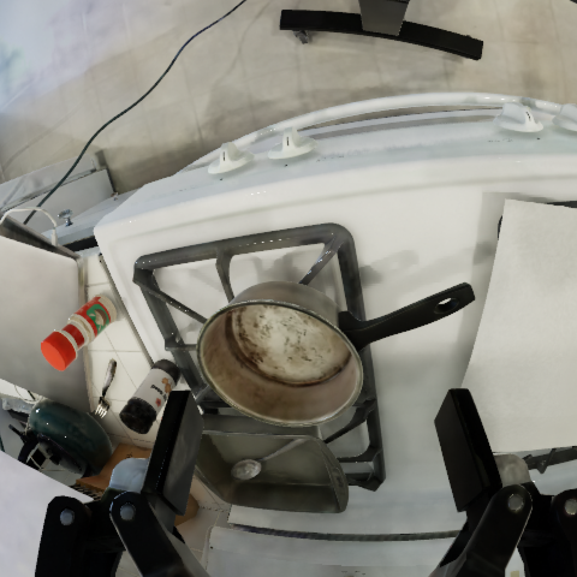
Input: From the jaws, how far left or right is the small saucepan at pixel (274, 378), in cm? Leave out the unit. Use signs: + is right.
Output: -4.3
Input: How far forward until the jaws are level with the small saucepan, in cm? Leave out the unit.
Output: 18.1
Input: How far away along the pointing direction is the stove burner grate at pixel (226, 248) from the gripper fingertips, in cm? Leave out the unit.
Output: 22.5
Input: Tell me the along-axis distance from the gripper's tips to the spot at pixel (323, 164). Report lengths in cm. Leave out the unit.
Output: 25.0
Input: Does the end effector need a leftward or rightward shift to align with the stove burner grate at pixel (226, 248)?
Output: left
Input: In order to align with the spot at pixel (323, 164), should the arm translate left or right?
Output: right
